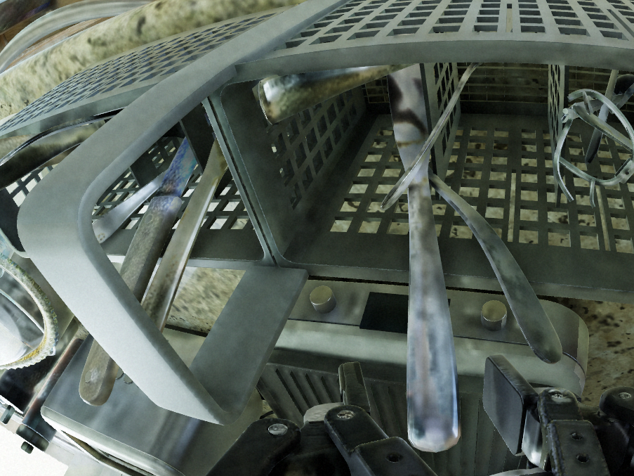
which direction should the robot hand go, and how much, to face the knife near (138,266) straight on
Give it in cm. left 13.0 cm; up 3.4 cm
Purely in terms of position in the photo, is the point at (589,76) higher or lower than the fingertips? higher
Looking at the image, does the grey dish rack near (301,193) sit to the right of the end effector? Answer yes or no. no
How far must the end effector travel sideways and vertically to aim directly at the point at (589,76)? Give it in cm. right 11.6 cm; up 14.2 cm
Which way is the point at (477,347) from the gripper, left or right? right
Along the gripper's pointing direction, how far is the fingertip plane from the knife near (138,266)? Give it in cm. 5.8 cm
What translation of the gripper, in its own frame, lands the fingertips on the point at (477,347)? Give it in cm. right 7.0 cm; down 4.2 cm; forward 13.7 cm
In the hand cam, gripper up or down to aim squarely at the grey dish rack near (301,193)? up
